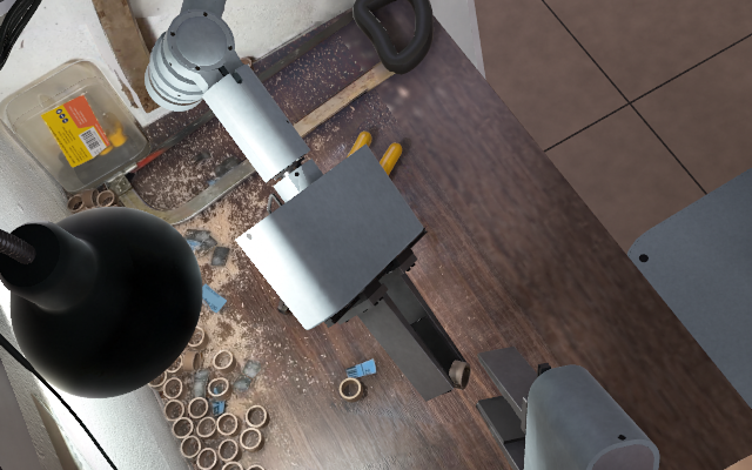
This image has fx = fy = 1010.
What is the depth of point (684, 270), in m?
1.34
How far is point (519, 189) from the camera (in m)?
1.00
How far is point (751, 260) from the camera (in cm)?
132.7
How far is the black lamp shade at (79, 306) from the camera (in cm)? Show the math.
Real span ≈ 11.9 cm
Edges: (11, 321), (201, 282)
Apparent span = √((201 - 11)² + (321 - 282)²) = 194 px
Distance from the camera = focal length · real span / apparent span = 1010 · 11.9 / 194 = 62.0 cm
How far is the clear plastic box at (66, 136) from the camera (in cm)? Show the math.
Real span ≈ 10.5 cm
Edges: (34, 156), (123, 101)
Apparent span = √((123 - 34)² + (156 - 101)²) = 105 px
Distance from the camera = focal length · real span / apparent span = 1010 · 10.5 / 105 = 101.0 cm
